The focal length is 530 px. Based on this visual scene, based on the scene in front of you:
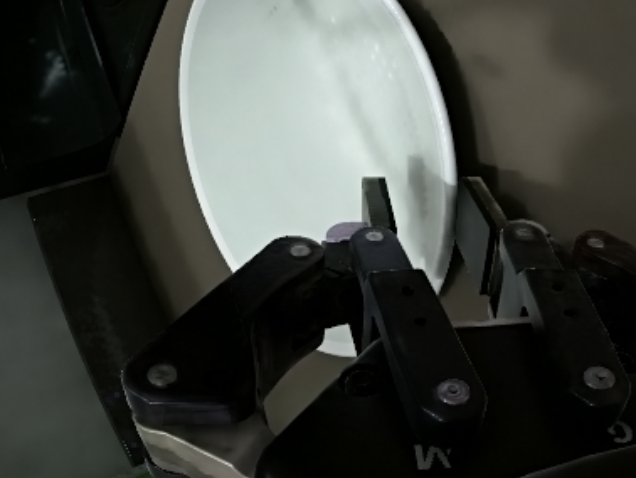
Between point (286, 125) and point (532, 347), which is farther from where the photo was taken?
point (286, 125)

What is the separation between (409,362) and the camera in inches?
3.26

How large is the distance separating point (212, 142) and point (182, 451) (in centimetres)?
24.4

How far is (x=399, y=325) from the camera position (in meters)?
0.09

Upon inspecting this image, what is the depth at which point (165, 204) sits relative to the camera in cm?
44.7

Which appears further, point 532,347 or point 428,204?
point 428,204

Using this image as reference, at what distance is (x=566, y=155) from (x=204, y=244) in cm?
30.2

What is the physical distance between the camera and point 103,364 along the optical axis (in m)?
0.51

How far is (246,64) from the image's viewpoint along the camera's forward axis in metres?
0.26

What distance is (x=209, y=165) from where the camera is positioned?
0.31m

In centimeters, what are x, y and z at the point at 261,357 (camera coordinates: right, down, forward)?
(-1.2, 2.5, 10.7)

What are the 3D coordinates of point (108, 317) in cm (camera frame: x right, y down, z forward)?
(-22.1, 8.7, 52.6)

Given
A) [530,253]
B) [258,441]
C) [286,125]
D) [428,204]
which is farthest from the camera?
[286,125]

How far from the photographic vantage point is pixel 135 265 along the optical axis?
21.96 inches

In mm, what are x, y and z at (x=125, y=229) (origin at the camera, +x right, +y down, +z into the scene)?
(-216, -7, 565)

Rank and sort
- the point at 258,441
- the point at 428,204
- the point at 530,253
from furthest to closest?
the point at 428,204
the point at 530,253
the point at 258,441

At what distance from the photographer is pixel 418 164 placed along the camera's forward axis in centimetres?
18.9

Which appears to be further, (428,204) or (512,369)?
(428,204)

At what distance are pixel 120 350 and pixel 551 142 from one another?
1.588 ft

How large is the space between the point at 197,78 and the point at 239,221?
8.8 cm

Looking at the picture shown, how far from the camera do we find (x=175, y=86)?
1.186 feet

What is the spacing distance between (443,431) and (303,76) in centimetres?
19.5

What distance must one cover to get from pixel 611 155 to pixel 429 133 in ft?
0.20
